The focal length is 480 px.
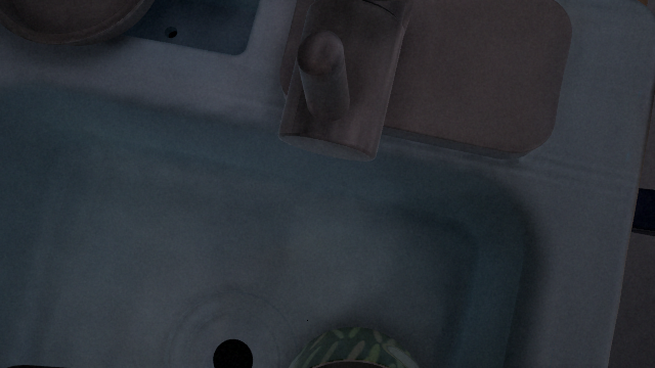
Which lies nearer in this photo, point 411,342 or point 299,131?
point 299,131

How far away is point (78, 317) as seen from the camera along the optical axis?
213 millimetres

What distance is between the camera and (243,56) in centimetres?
16.4

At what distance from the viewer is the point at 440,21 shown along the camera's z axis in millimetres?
150

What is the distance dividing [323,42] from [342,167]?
10.5 centimetres

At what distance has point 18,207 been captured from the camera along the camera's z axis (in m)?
0.199

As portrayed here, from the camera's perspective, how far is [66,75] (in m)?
0.169

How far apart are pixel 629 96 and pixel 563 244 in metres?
0.053

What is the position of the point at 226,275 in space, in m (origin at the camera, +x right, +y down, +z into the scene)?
(-0.045, 0.041, 0.211)

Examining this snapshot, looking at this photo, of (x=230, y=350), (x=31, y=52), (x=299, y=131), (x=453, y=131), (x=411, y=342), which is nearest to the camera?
(x=299, y=131)

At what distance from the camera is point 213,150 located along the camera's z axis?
195 mm

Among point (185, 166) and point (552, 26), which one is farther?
point (185, 166)

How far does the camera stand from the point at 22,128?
191 millimetres

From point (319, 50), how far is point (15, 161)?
0.562 feet

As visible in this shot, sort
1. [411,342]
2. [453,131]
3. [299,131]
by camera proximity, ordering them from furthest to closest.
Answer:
[411,342]
[453,131]
[299,131]

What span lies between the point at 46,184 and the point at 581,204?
0.694ft

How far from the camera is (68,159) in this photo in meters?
0.215

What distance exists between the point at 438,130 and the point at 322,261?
0.088 m

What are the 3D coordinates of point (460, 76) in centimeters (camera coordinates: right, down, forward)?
(4.1, -3.3, 14.7)

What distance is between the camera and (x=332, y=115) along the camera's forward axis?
102mm

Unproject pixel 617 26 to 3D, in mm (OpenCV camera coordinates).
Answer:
(95, -52, 156)

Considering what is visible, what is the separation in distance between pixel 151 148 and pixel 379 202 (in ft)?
0.335

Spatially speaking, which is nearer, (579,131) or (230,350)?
(579,131)
